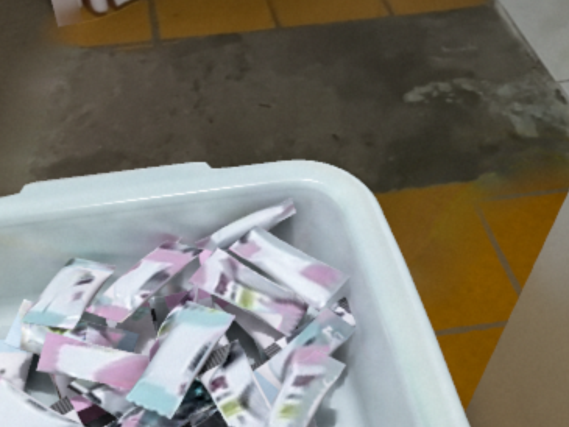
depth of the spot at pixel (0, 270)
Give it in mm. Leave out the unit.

413

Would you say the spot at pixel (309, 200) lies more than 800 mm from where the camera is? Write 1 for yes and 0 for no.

0

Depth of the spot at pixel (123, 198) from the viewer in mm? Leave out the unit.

408

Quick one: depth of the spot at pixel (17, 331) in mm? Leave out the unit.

373

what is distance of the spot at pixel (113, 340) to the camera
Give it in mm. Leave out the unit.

381

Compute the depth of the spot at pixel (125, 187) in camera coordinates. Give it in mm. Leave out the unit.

413

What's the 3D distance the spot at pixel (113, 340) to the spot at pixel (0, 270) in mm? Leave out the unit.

88

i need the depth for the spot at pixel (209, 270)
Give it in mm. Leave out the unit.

393

